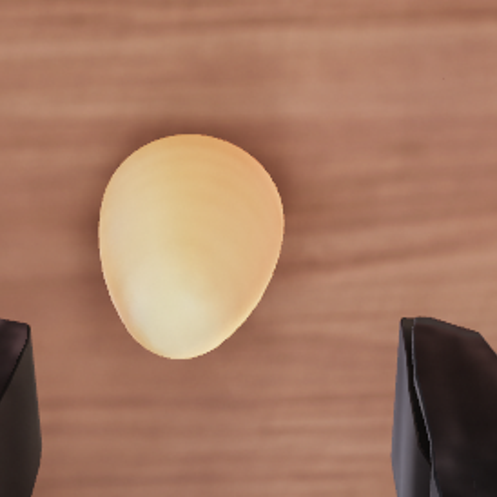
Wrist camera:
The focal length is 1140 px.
The true width of the egg shaped toy seen at (194, 198) is 3.2 cm.
